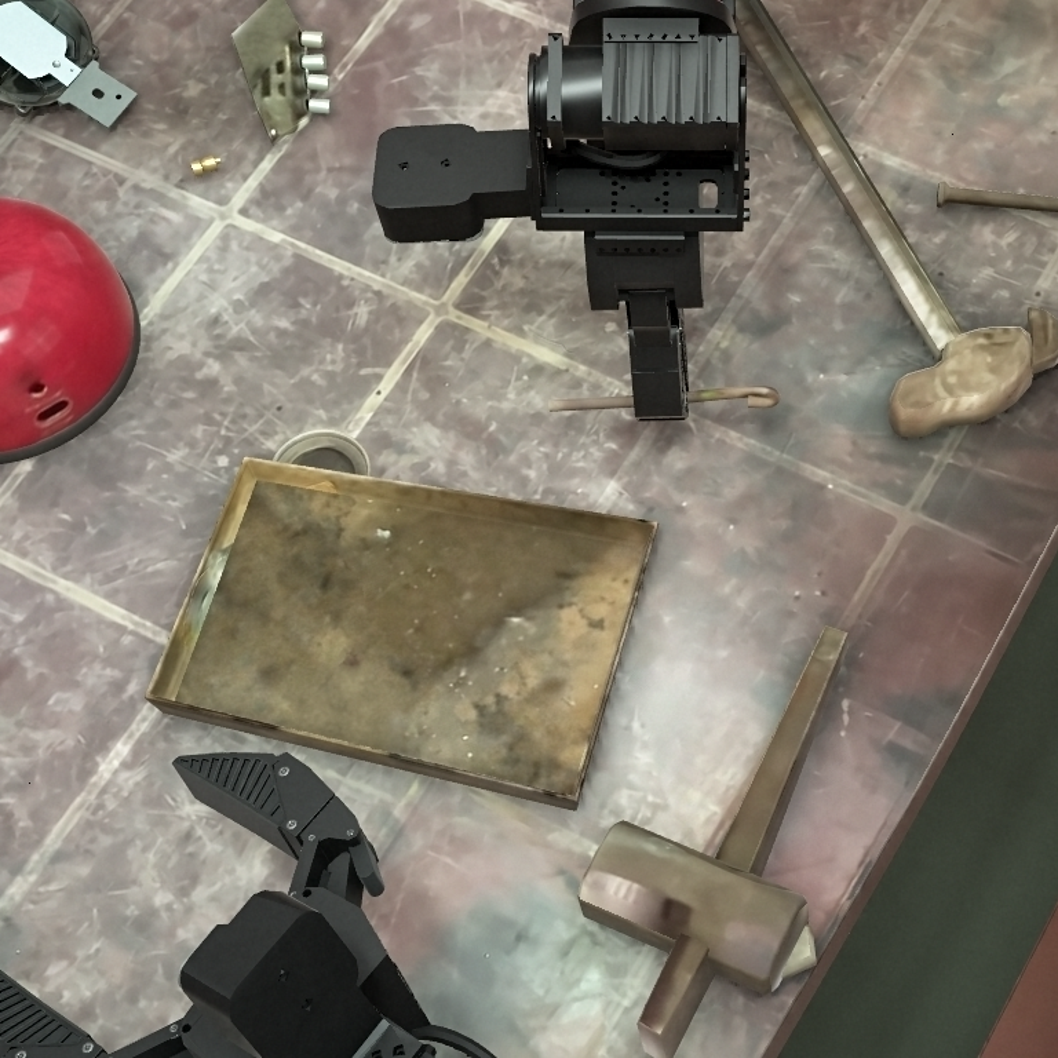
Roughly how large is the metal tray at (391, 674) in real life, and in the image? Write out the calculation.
Real size ~ 23.8 cm
Edges: (198, 567), (618, 667)
Apparent size = sqrt((618 - 198)**2 + (667 - 567)**2) = 432 px
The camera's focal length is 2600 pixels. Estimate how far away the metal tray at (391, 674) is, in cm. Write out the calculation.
Distance = focal length * real size / apparent size = 2600 * 23.8 / 432 = 143.2 cm
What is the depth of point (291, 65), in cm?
160.6
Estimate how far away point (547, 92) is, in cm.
113.3
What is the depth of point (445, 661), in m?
1.39
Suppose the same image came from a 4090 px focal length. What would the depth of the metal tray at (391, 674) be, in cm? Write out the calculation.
Distance = focal length * real size / apparent size = 4090 * 23.8 / 432 = 225.3 cm
